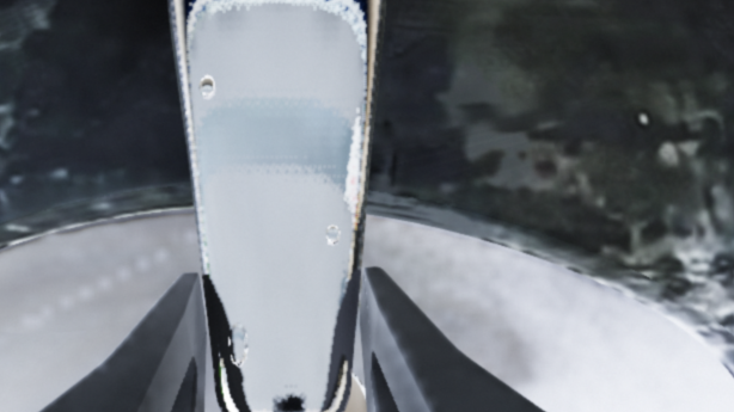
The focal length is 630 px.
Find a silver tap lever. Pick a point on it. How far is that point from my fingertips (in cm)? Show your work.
Where the fingertips would meet: pixel (282, 296), depth ≈ 11.0 cm
Silver tap lever: pixel (298, 127), depth ≈ 11.2 cm
Ahead = object depth - fingertip depth = 11.2 - 11.0 = 0.2 cm
Right of the fingertips ≈ 0.3 cm
Down from the fingertips ≈ -3.0 cm
Straight-line distance = sqrt(ahead^2 + right^2 + down^2) = sqrt(0.2^2 + 0.3^2 + (-3.0)^2) = 3.0 cm
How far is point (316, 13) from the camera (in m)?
0.119
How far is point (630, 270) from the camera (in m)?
0.223
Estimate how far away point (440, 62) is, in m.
0.244
